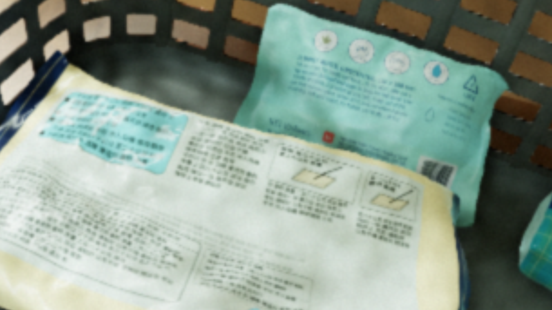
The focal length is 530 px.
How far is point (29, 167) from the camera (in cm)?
19.0
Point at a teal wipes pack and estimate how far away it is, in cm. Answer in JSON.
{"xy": [371, 107], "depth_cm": 23.9}
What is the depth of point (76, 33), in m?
0.271
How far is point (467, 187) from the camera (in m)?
0.238
